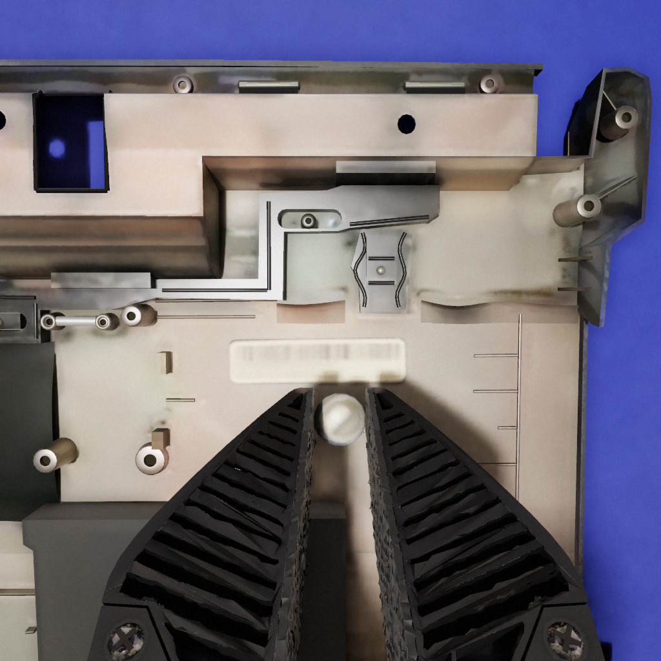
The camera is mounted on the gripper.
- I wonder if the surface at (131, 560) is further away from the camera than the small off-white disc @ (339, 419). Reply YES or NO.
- NO
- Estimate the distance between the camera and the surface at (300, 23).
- around 15.7 cm
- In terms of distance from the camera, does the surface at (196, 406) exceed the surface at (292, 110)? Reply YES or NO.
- YES
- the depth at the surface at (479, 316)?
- around 15.6 cm
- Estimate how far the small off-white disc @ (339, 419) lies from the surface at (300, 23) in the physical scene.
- around 11.7 cm
